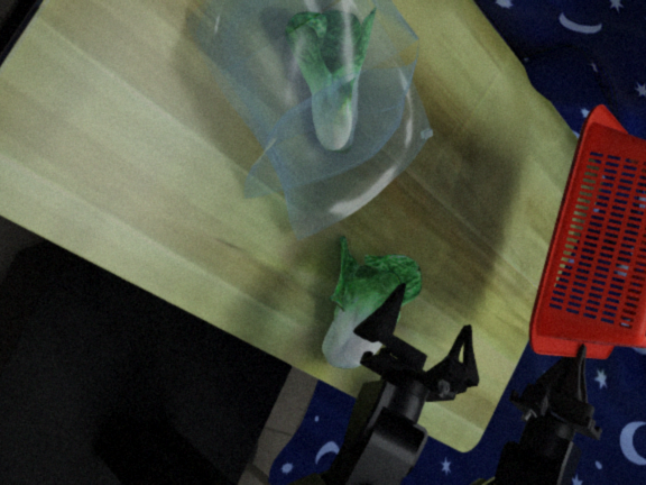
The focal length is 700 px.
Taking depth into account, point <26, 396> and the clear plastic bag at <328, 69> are 858 mm apart.
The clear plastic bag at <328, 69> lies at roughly 794 mm from the camera.
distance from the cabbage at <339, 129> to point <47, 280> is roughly 666 mm
